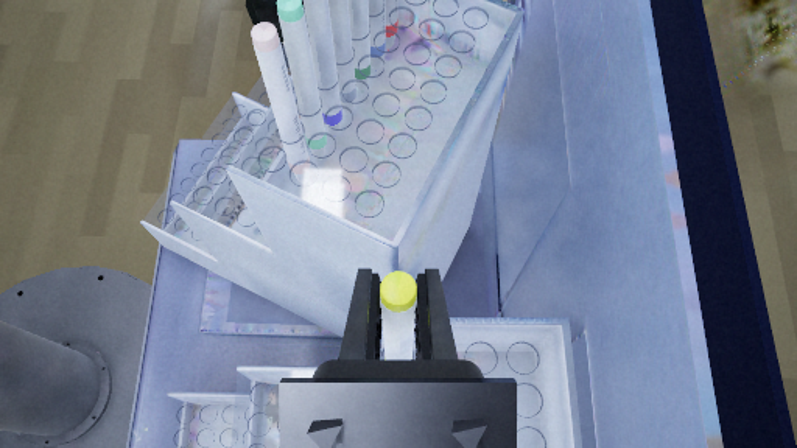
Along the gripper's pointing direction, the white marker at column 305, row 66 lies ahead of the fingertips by 0.122 m.
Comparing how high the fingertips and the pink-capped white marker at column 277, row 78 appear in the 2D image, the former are lower.
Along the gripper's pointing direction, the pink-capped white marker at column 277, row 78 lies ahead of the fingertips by 0.103 m.
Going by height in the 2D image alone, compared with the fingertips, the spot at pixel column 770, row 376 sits lower.
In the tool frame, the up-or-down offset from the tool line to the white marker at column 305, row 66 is 0.045 m up.
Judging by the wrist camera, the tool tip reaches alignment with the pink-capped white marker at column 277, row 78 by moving up.
